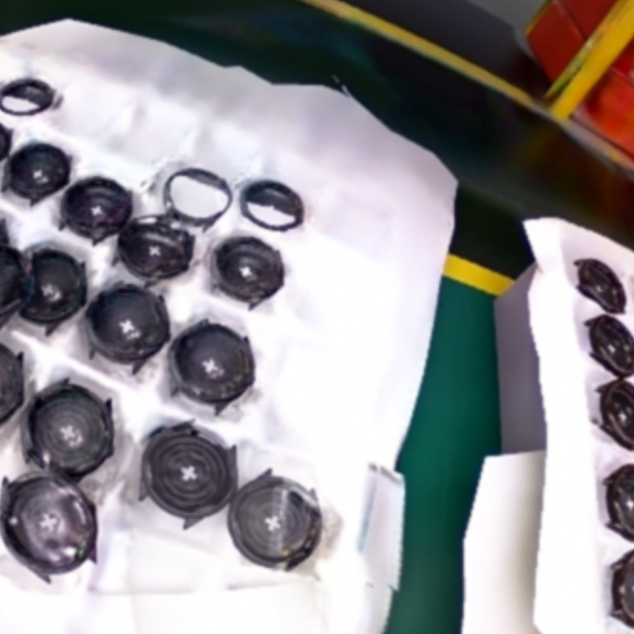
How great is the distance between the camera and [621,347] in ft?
0.95

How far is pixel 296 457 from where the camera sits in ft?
0.82

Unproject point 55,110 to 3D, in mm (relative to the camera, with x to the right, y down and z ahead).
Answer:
(-194, -143, 305)

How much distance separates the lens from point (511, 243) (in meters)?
0.44

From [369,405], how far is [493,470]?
0.251ft

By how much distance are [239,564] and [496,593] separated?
120mm

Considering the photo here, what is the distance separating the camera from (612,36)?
531 millimetres

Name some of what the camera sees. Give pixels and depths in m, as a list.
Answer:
- white tray (568, 504): 0.202 m
- black component (199, 337): 0.265 m

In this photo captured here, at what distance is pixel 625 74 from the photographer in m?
0.60

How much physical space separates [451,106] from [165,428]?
0.49 m

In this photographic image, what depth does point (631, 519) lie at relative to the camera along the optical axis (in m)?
0.22

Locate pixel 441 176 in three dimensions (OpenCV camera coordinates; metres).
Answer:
(0.113, -0.126, 0.425)

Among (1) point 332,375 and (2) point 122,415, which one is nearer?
(2) point 122,415

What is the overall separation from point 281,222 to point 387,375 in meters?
0.12

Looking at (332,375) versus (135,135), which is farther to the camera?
(135,135)

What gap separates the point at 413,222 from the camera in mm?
369

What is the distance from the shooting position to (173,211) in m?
0.29

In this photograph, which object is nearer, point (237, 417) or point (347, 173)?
point (237, 417)
